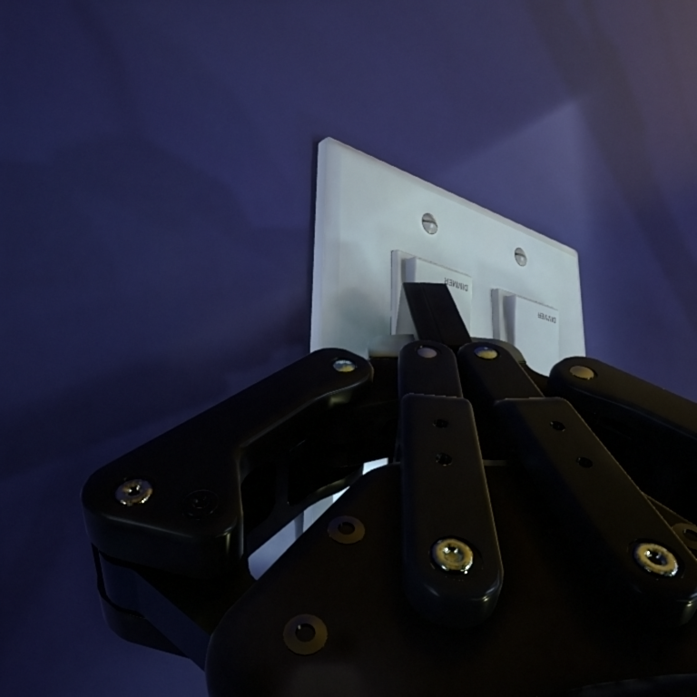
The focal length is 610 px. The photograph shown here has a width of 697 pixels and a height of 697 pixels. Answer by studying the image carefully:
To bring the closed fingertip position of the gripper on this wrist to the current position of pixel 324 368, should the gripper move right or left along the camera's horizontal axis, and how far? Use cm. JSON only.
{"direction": "left", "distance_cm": 2.4}

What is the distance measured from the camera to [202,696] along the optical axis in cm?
13.1

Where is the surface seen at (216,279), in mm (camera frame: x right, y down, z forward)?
(-33, -17, 151)

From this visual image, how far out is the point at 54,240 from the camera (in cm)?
12.9

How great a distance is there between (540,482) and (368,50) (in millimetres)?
164

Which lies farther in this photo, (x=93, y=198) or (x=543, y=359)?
(x=543, y=359)

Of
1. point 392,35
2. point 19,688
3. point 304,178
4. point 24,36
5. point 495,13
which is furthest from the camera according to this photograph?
point 495,13

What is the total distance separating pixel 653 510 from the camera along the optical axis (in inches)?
3.26

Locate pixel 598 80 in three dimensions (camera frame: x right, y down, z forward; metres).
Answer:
(0.124, -0.133, 0.303)

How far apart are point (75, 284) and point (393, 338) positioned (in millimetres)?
70

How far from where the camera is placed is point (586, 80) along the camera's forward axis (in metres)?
0.295

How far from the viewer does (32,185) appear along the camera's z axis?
129mm

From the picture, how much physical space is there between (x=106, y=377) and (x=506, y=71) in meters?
0.208

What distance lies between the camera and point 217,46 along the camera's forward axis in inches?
6.49

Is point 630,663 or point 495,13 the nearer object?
point 630,663

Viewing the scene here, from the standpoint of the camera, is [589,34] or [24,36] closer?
[24,36]

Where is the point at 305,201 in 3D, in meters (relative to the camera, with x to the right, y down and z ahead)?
(-0.012, -0.042, 0.173)

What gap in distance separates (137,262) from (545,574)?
0.351 feet

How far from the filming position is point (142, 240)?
14.1 centimetres

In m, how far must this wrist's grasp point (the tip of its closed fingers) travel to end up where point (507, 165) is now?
0.102

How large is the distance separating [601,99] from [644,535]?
28.0 centimetres

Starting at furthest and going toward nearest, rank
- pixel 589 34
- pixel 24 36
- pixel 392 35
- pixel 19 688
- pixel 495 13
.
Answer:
pixel 589 34, pixel 495 13, pixel 392 35, pixel 24 36, pixel 19 688

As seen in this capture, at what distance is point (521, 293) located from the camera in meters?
0.220

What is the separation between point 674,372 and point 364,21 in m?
0.214

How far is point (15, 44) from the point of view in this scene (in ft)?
0.433

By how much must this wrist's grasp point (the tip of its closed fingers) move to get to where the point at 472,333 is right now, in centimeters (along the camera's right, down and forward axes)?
(2.0, 0.5, 2.8)

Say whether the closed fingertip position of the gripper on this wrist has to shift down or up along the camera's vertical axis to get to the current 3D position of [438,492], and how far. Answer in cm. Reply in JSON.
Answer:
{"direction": "down", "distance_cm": 2.9}
